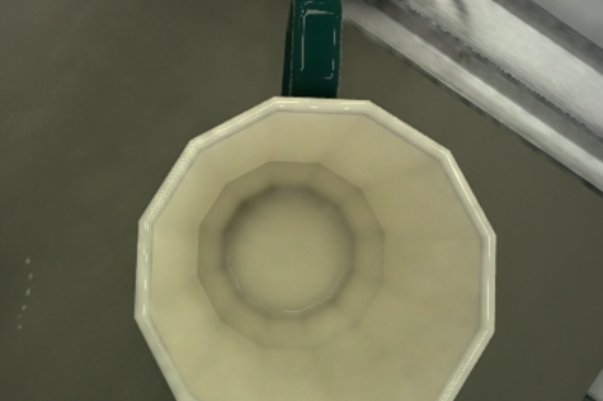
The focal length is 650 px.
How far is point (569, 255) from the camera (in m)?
0.259
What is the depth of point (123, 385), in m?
0.256
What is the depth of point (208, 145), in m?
0.149
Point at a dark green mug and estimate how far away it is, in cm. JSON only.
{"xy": [375, 237], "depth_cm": 23.6}
